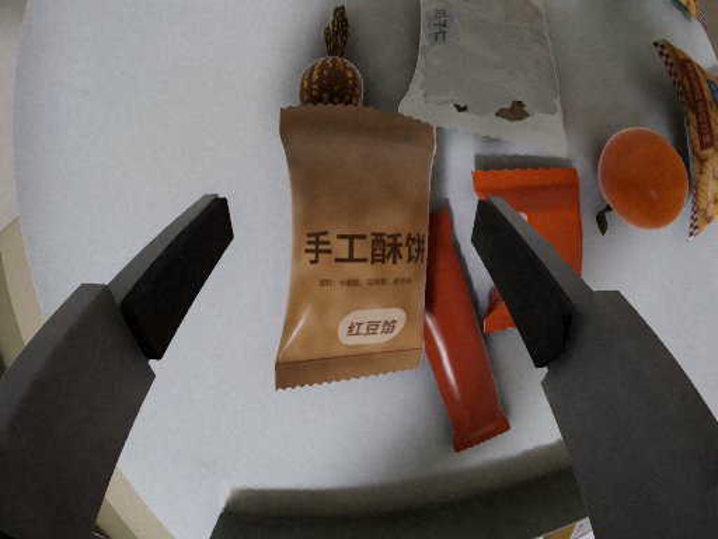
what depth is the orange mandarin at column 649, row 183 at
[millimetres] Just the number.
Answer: 86
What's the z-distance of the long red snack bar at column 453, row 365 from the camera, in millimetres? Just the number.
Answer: 124
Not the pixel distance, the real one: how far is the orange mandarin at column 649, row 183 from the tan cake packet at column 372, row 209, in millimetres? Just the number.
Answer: 109
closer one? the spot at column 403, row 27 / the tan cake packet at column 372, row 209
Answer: tan cake packet at column 372, row 209
